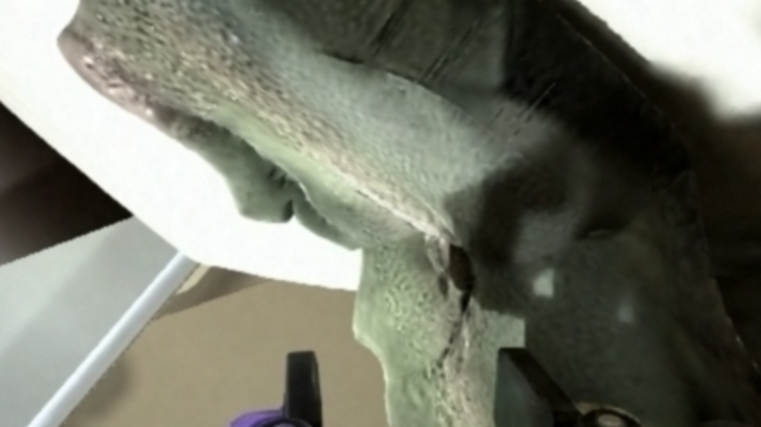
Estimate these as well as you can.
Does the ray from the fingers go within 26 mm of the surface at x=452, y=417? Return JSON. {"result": false}
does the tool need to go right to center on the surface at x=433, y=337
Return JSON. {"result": true}
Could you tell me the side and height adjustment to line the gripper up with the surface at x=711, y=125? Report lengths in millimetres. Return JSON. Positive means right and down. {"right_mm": 80, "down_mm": -63}
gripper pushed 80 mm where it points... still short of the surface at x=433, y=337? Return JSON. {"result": false}
